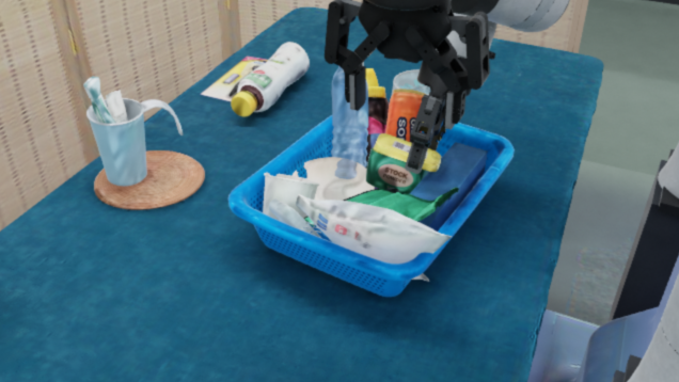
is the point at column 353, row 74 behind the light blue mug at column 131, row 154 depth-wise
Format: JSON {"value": false}
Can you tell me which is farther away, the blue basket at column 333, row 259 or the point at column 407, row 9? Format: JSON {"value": "blue basket at column 333, row 259"}
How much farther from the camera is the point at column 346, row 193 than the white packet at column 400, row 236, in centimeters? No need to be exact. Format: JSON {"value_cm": 25}
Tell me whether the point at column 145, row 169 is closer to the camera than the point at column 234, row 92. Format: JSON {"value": true}
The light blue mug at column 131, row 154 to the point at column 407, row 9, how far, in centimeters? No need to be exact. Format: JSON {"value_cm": 58}
